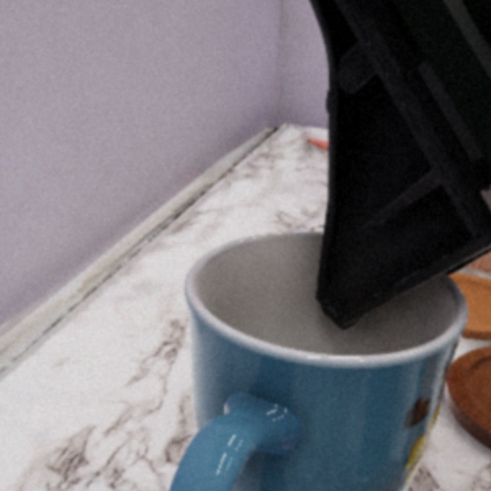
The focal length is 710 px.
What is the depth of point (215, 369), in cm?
19.5
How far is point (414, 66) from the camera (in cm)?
18.1
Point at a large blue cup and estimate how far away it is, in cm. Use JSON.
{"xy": [274, 403], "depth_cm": 18.6}
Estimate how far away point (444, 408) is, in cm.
42.0
